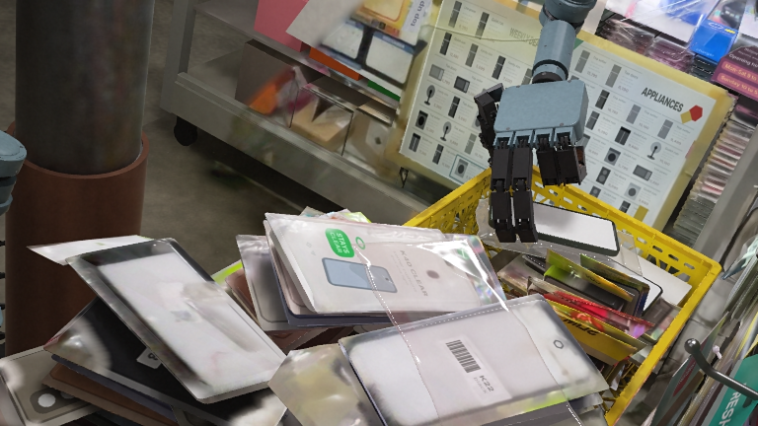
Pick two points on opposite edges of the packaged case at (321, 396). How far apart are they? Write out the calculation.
Actual size ≈ 5.1 cm
Endpoints: (291, 413), (356, 377)
Size in the image = √((356 - 291)² + (413 - 377)²) = 74 px
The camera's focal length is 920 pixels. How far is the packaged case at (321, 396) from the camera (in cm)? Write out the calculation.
Depth = focal length · actual size / size in the image = 920 · 5.1 / 74 = 63.4 cm
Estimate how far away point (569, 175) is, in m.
1.12
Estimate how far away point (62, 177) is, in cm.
98.6
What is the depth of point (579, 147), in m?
1.17
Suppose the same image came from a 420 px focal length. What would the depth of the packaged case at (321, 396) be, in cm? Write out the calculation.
Depth = focal length · actual size / size in the image = 420 · 5.1 / 74 = 28.9 cm
